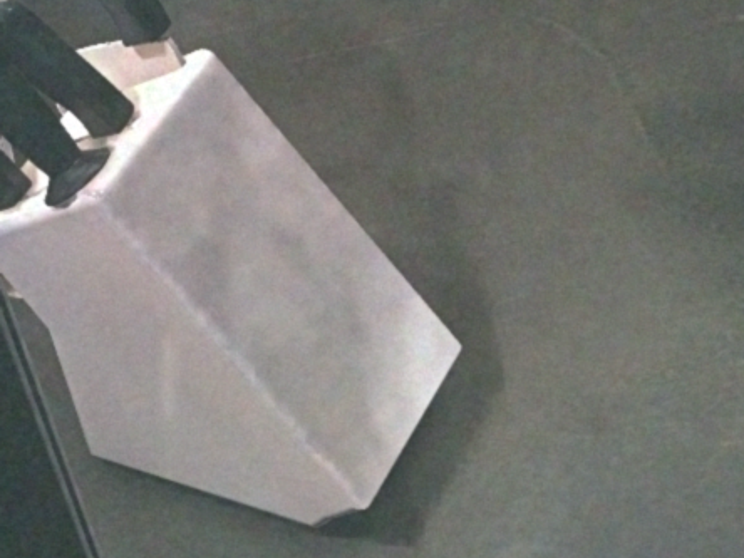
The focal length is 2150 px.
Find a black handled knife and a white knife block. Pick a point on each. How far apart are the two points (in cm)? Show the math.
Black handled knife: at (69, 74), depth: about 62.5 cm
White knife block: at (230, 352), depth: about 64.3 cm
Gap across the image: about 9.2 cm
Depth gap = 64.3 - 62.5 = 1.8 cm
Straight-line distance = sqrt(gap across the image^2 + depth gap^2) = sqrt(9.2^2 + 1.8^2) = 9.4 cm
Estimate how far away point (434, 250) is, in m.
0.78
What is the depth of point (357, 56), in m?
0.86
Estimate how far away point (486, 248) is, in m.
0.78
